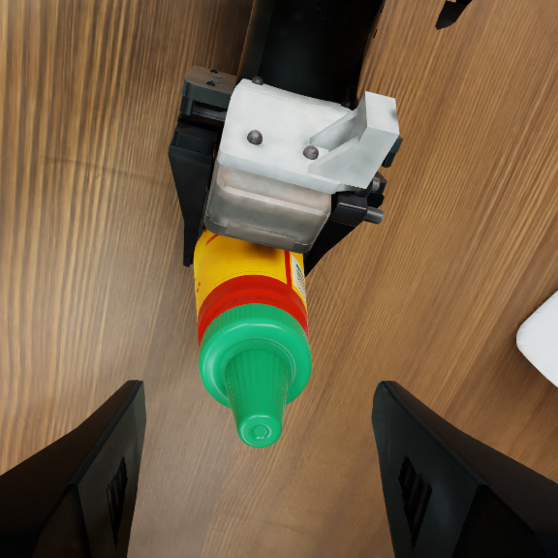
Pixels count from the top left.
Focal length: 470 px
How far must the arm move sideways so the gripper is aligned with the point at (350, 506)? (Unit: mm) Laterally, the point at (350, 506) lies away from the gripper tips by 91 millimeters right.
relative position of the point at (225, 24) wrt fingertips in gripper coords
(Unit: mm) In the tool frame, the point at (225, 24) is offset from the fingertips by 14 millimeters left, 117 millimeters up and 174 millimeters forward.
Please report the up or down distance, in the wrist camera image, between the gripper's pointing line and the point at (350, 506). (Unit: mm) In the eye-in-hand camera, the up/down gap between the gripper's aim and the point at (350, 506) is 256 millimeters down.
How much approach distance remains between the fingertips and the point at (350, 506)? (Unit: mm) Along the gripper's pointing direction, the point at (350, 506) lies ahead of the fingertips by 173 millimeters.
